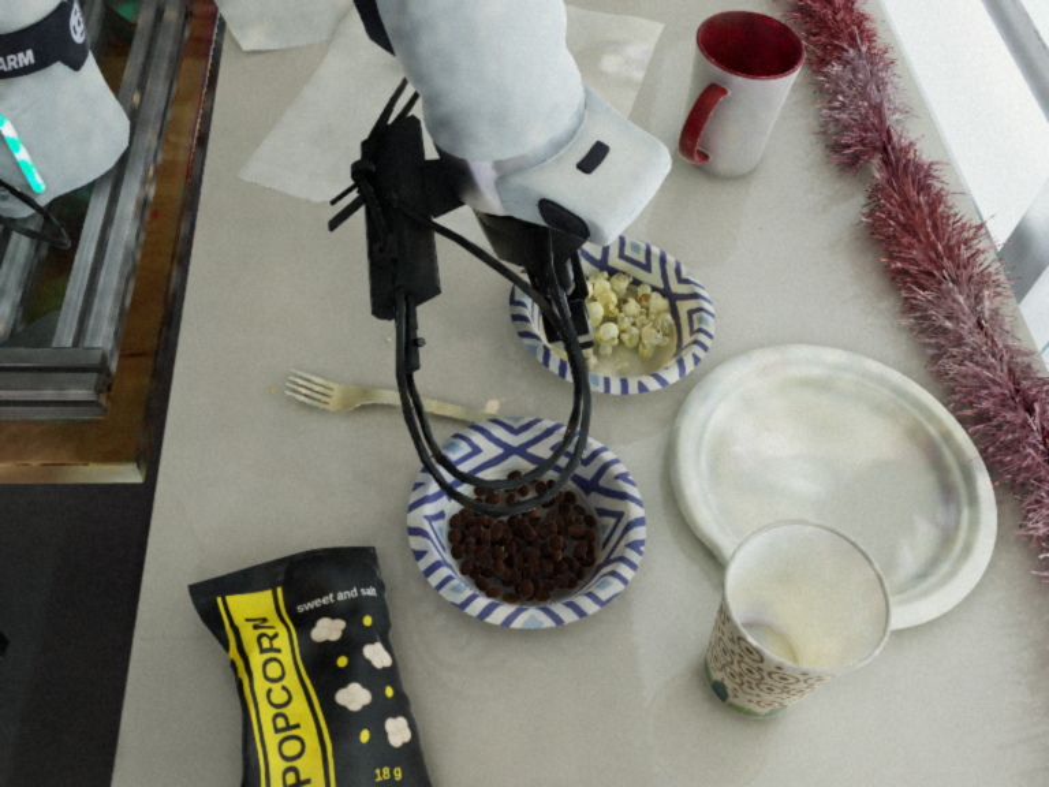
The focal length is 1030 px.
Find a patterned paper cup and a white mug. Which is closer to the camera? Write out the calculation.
Patterned paper cup: pixel (816, 616), depth ~ 60.6 cm
White mug: pixel (716, 126), depth ~ 84.7 cm
Depths: 60.6 < 84.7
Closer: patterned paper cup
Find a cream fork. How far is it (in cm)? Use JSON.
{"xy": [342, 396], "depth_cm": 72.1}
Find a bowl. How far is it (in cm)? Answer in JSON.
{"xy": [615, 522], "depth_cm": 65.8}
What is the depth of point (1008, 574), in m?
0.687
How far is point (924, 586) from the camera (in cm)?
66.0
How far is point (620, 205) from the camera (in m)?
0.535
